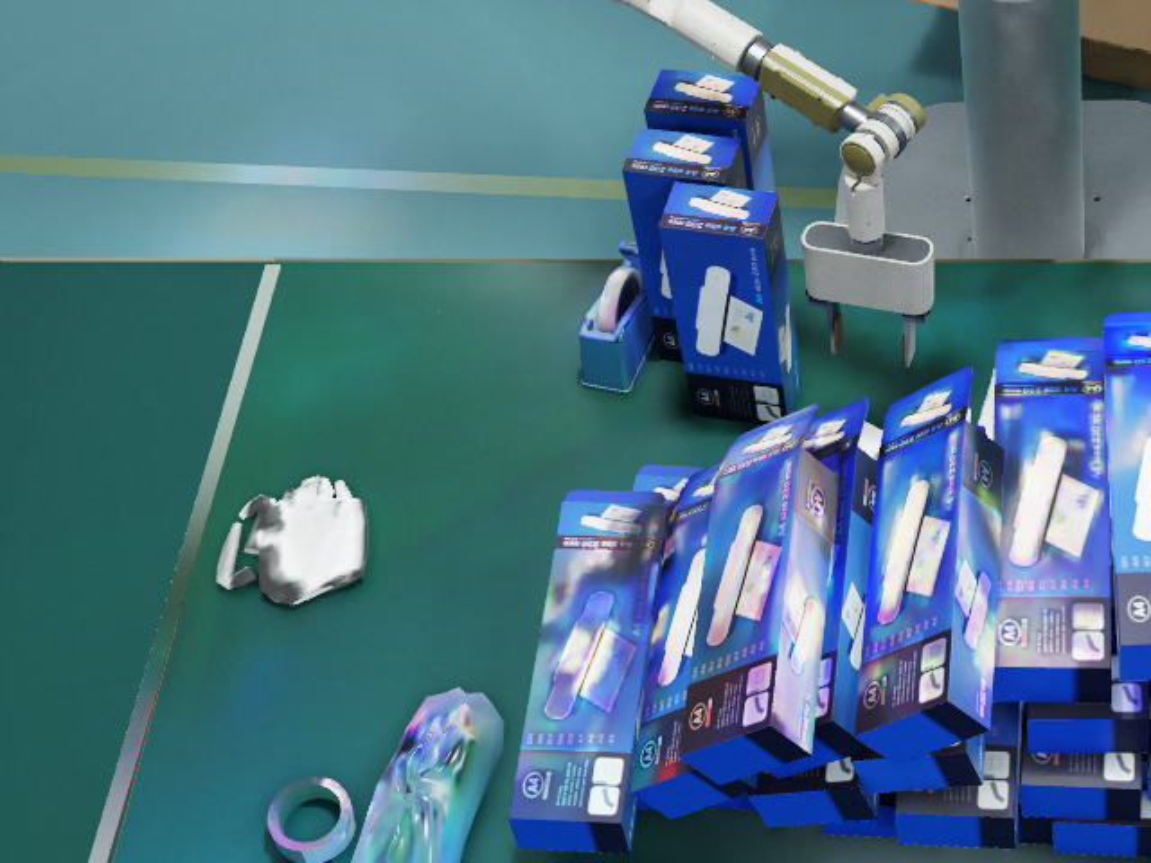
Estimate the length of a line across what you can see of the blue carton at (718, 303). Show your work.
Actual size ≈ 14.3 cm
Edge pixels: (674, 309), (790, 294)
Apparent size = √((790 - 674)² + (309 - 294)²) = 117 px
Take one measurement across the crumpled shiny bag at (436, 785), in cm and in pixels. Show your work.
Actual size ≈ 12.0 cm
Edge pixels: (386, 766), (480, 802)
Apparent size = √((480 - 386)² + (802 - 766)²) = 101 px
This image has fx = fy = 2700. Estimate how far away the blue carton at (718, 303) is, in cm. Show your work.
Distance from the camera = focal length × actual size / apparent size = 2700 × 14.3 / 117 = 330.0 cm
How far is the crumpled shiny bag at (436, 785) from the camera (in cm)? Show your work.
Distance from the camera = focal length × actual size / apparent size = 2700 × 12.0 / 101 = 320.8 cm
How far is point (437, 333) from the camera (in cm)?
357.4
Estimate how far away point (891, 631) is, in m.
2.83
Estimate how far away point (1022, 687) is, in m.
2.83
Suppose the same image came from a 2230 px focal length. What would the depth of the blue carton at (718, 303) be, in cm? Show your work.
Distance from the camera = focal length × actual size / apparent size = 2230 × 14.3 / 117 = 272.6 cm
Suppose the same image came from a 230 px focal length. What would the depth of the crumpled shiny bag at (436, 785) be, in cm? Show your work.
Distance from the camera = focal length × actual size / apparent size = 230 × 12.0 / 101 = 27.3 cm
